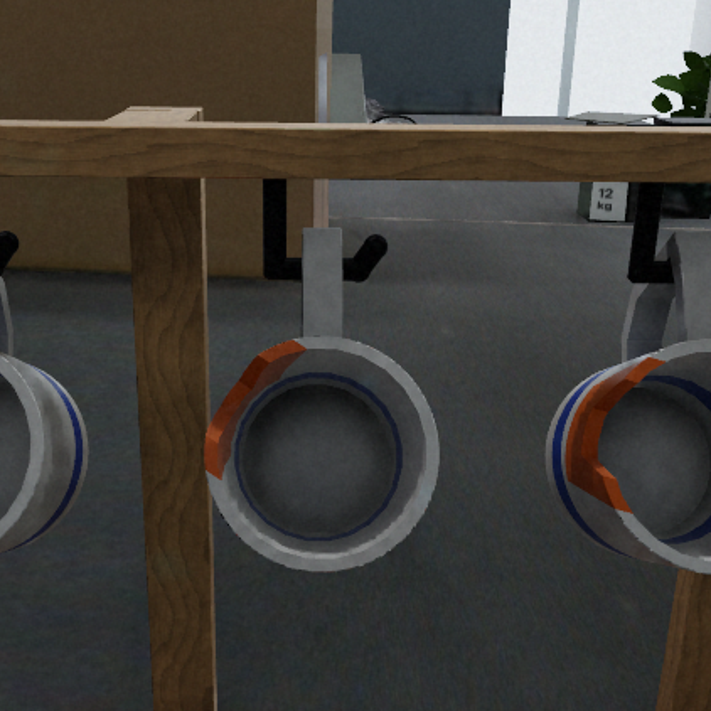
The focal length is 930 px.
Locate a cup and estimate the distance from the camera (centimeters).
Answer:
(299,472), 27.1 centimeters

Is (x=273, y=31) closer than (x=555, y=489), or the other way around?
(x=555, y=489)

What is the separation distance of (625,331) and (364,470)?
0.086 meters

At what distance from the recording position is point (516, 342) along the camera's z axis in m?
0.839

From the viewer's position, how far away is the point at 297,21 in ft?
3.021

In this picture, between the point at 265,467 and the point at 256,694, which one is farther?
the point at 256,694

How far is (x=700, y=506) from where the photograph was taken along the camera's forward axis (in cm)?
27.6

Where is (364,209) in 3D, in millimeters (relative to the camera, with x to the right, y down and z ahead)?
(14, -226, 1437)

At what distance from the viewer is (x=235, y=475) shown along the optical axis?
246mm

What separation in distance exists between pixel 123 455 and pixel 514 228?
0.857 metres

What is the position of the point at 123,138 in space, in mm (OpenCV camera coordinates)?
(-55, -51, 217)

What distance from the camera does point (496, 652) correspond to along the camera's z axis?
421mm

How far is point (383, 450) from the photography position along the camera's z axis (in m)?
0.273

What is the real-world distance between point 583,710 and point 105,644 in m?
0.209

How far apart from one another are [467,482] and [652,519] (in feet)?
0.997

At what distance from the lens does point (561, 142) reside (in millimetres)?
223

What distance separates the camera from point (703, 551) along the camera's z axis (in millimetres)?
240

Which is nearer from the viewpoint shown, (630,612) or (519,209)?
(630,612)
